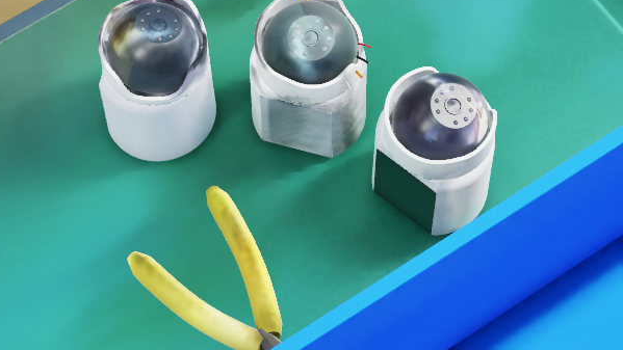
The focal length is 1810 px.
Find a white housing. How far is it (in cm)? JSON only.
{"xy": [338, 109], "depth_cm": 140.2}
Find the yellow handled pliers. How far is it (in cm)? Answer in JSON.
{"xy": [225, 334], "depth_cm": 115.4}
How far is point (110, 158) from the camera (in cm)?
148.2
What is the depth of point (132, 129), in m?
1.436
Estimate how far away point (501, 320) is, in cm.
112.6
